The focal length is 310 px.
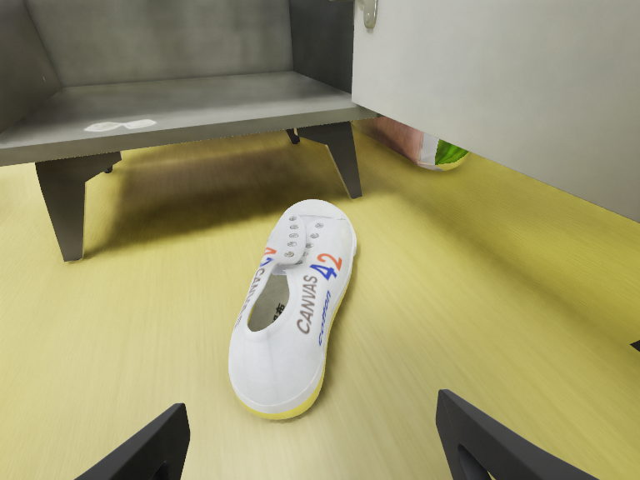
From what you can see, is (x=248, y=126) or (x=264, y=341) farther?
(x=248, y=126)

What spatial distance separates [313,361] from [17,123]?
14.74 inches

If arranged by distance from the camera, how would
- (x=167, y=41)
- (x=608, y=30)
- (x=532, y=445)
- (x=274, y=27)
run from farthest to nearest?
(x=274, y=27), (x=167, y=41), (x=608, y=30), (x=532, y=445)

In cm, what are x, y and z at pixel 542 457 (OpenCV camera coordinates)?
(4.5, 4.4, 6.4)

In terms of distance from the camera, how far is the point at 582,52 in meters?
0.153

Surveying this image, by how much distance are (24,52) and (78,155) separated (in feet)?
0.766

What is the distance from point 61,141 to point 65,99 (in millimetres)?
201

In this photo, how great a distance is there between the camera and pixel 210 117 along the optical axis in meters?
0.324

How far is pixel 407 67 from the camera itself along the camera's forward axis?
266 millimetres

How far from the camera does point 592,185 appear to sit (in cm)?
16.3

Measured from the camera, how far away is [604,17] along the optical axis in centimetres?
14.2

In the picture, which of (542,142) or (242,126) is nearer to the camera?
(542,142)

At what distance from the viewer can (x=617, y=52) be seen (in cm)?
14.1

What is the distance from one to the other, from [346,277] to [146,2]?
0.509m

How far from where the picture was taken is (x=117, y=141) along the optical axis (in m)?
0.283

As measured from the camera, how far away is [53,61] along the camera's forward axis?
46.0 centimetres

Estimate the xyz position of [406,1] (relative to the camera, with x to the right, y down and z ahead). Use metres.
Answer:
(0.068, -0.189, 0.249)
